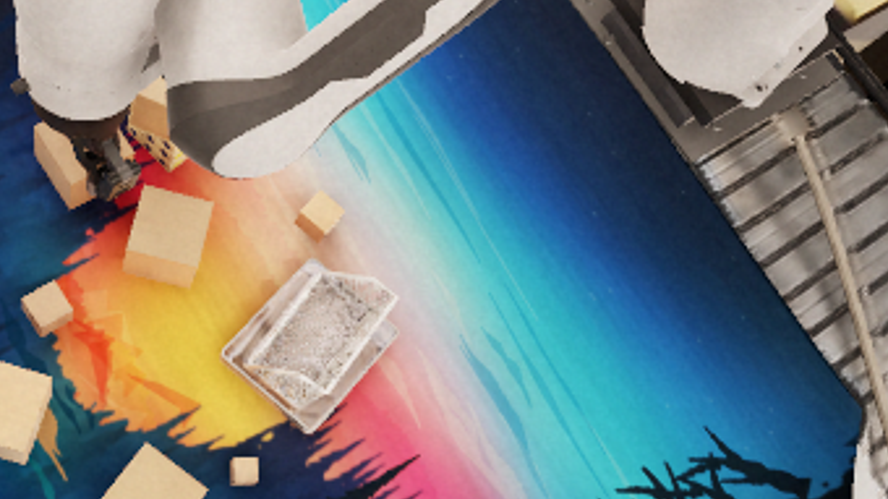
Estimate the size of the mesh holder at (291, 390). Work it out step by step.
Actual span ≈ 12.0 cm
Edges: (278, 391), (366, 277)
Apparent span = √((366 - 278)² + (391 - 277)²) = 144 px
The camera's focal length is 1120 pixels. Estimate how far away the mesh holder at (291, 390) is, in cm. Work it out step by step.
Distance = focal length · actual span / apparent span = 1120 · 12.0 / 144 = 93.3 cm
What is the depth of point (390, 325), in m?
0.988
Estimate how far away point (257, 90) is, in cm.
65.6
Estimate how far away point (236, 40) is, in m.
0.670
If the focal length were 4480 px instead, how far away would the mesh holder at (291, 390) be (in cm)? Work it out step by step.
Distance = focal length · actual span / apparent span = 4480 · 12.0 / 144 = 373.3 cm
